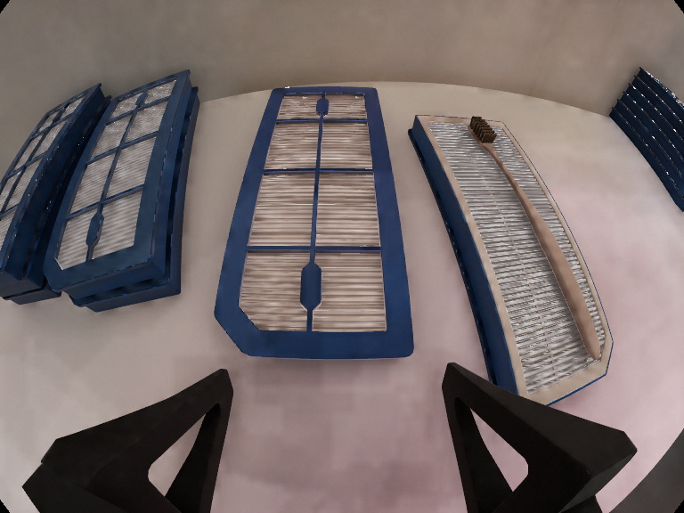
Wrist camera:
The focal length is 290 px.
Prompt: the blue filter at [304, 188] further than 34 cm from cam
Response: no

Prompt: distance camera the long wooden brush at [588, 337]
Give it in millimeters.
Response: I'd estimate 103 mm.

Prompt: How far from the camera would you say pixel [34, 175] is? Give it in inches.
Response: Roughly 4.4 in from the viewpoint.

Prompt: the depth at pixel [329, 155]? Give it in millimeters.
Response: Depth: 171 mm.

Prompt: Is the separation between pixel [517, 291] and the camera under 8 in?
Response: yes

